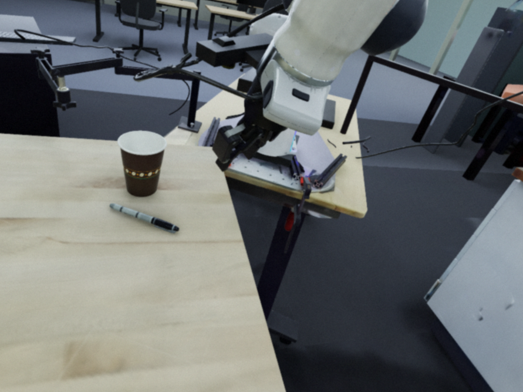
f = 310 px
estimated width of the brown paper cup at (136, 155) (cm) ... 7
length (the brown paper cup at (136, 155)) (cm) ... 13
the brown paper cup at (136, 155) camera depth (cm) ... 55
